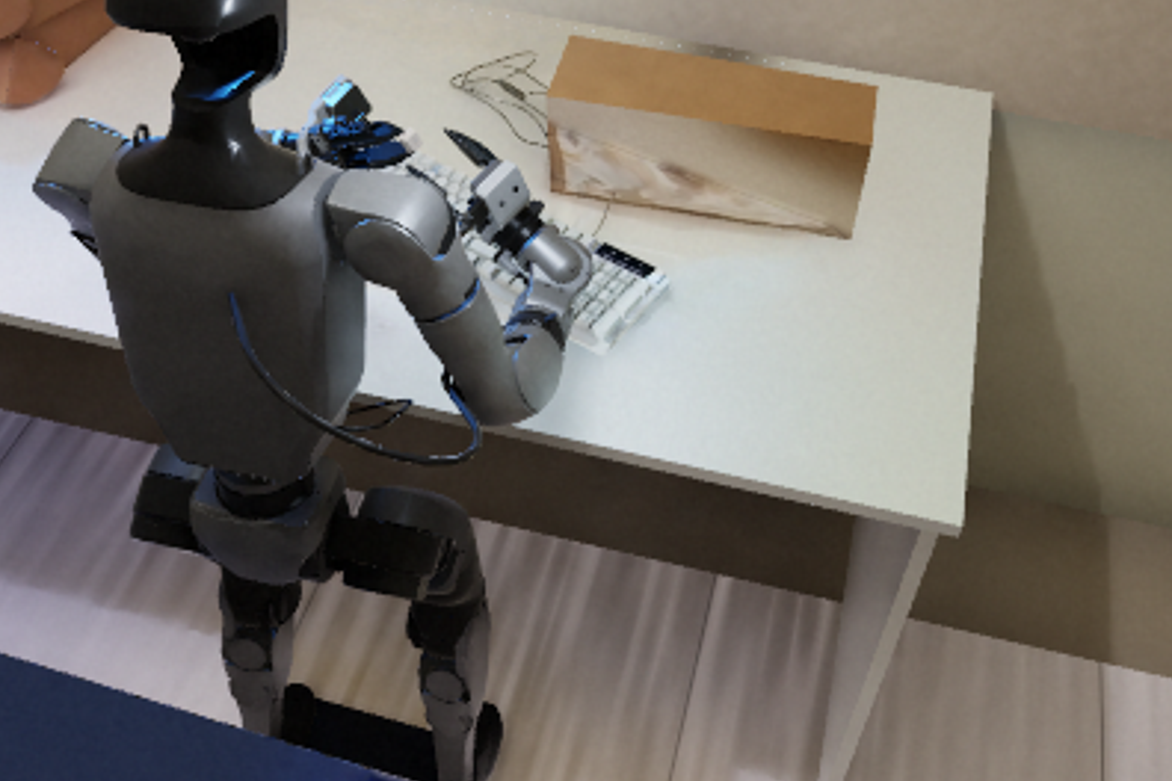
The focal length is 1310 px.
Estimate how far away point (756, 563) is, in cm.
214.7
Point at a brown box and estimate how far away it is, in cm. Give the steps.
Pixel: (622, 140)
Edges: (548, 111), (866, 164)
Apparent size = √((866 − 548)² + (164 − 111)²) = 322 px
True size ≈ 35.2 cm
Depth = focal length × true size ÷ apparent size = 1310 × 35.2 ÷ 322 = 143.2 cm
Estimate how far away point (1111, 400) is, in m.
2.06
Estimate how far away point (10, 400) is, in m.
2.33
